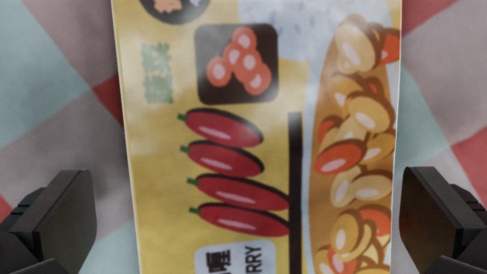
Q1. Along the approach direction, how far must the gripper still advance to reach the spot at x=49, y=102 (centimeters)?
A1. That'd be 0.8 cm.

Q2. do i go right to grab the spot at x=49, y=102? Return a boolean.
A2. False

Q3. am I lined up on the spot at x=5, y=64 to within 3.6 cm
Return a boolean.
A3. False

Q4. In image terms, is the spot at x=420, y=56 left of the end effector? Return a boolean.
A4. False

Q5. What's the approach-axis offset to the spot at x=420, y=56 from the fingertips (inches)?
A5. Around 0.9 in to go.

